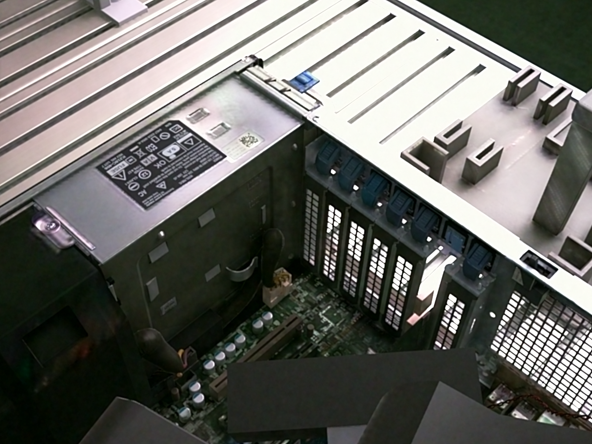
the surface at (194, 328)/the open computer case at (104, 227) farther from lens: The surface at (194, 328).
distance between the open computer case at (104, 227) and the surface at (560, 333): 10.9 inches.
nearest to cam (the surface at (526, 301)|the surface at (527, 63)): The surface at (526, 301).
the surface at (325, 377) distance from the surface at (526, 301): 9.2 inches.
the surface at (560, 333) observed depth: 18.6 inches.
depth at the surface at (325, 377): 11.2 inches.
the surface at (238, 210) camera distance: 20.4 inches.
